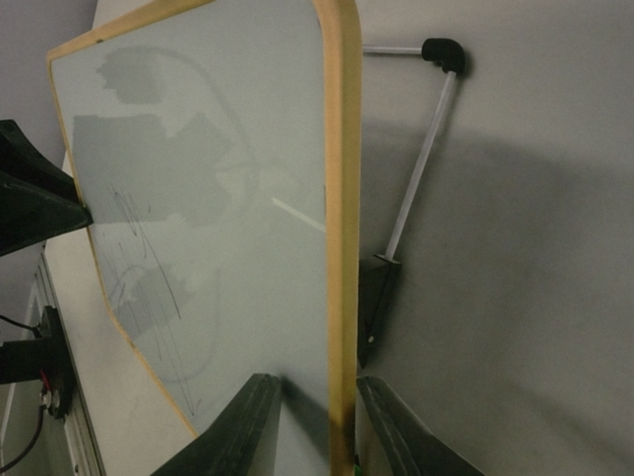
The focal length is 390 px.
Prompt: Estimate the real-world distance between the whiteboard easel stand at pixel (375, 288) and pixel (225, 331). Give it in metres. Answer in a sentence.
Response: In the real scene, the whiteboard easel stand at pixel (375, 288) and pixel (225, 331) are separated by 0.073m, point to point.

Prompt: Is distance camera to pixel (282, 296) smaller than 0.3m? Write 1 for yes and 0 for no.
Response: 1

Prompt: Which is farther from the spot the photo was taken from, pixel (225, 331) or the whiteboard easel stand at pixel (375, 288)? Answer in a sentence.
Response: Of pixel (225, 331) and the whiteboard easel stand at pixel (375, 288), the more distant from the viewpoint is the whiteboard easel stand at pixel (375, 288).

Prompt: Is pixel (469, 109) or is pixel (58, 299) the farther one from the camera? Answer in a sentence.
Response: Of pixel (469, 109) and pixel (58, 299), the camera is farther from pixel (58, 299).

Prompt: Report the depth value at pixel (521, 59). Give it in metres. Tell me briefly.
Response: The z-distance from the camera to pixel (521, 59) is 0.161m.

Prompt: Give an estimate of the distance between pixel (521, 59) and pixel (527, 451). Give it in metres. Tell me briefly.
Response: Pixel (527, 451) lies at a distance from pixel (521, 59) of about 0.155m.

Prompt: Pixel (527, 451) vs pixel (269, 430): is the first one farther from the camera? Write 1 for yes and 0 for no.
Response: 1

